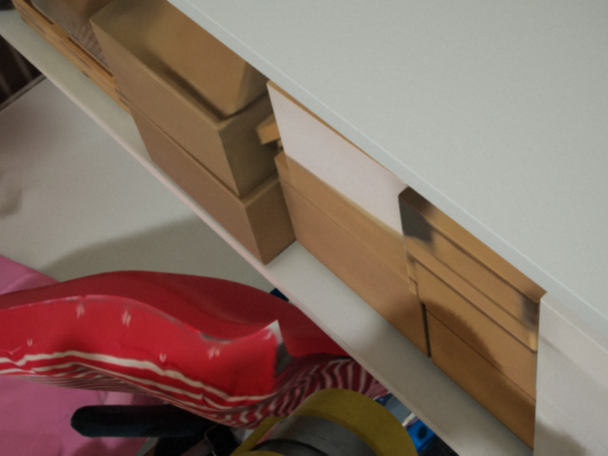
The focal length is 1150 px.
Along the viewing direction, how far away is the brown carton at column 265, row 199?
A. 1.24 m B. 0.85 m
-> B. 0.85 m
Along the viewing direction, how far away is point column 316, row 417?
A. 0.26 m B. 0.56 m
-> B. 0.56 m
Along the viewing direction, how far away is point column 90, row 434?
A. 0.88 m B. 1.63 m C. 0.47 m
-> A. 0.88 m
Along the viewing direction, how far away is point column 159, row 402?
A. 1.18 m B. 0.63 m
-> A. 1.18 m
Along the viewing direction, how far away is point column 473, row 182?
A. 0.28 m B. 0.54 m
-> B. 0.54 m
